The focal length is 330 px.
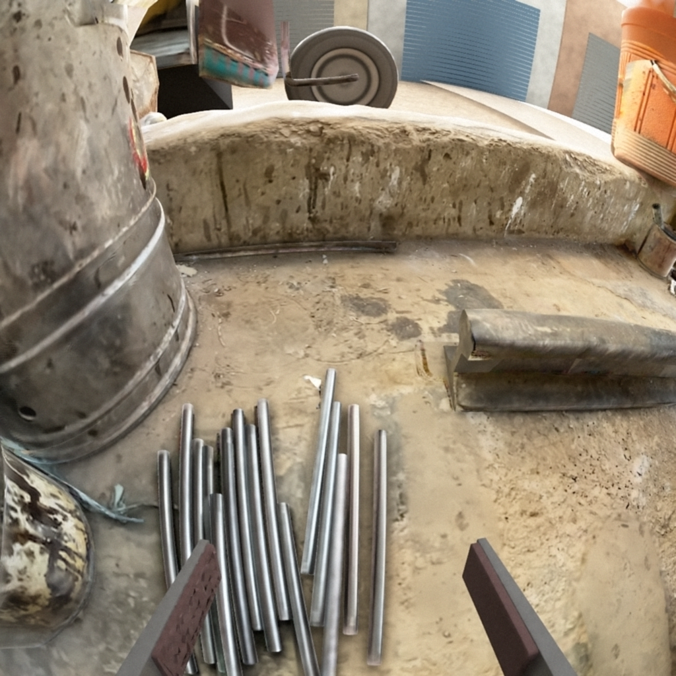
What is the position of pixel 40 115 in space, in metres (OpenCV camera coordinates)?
(-0.204, -0.152, 0.124)

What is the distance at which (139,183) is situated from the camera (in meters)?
0.266

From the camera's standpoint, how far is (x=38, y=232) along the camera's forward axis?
0.165 m

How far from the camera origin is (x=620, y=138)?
0.557m

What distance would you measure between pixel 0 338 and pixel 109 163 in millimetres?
172

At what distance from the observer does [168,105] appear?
3.294 ft

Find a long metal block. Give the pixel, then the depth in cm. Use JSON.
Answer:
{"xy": [497, 366], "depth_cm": 36.8}

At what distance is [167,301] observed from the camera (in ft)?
1.161

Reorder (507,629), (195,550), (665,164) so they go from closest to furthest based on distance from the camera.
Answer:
1. (507,629)
2. (195,550)
3. (665,164)

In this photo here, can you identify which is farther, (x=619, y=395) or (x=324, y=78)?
(x=324, y=78)

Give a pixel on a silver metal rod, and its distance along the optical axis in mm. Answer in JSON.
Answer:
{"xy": [373, 647], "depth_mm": 187}

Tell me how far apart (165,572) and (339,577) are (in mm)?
157

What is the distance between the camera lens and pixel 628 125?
0.506 meters

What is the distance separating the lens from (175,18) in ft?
1.728

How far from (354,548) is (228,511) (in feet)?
0.386

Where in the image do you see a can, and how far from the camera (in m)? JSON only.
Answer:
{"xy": [658, 240], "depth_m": 0.570}

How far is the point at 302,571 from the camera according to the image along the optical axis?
23.6 centimetres

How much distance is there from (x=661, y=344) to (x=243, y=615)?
584 millimetres

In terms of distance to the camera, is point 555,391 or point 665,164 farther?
point 665,164

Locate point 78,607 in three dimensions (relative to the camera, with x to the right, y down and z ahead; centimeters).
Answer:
(-24.8, 25.7, 17.0)
